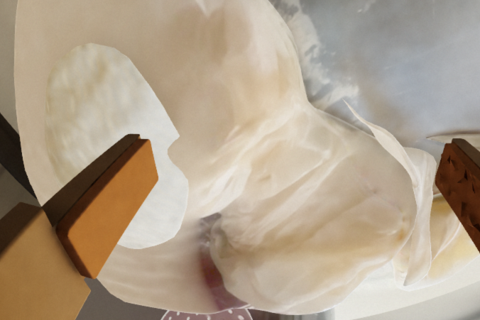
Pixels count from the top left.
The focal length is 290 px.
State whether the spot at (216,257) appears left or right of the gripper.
left

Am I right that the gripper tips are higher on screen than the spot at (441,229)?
yes

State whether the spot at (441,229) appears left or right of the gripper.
right

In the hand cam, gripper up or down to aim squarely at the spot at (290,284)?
down

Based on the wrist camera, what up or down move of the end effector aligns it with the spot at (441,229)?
down: 19 centimeters

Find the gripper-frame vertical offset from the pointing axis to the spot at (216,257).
down: 25 centimeters

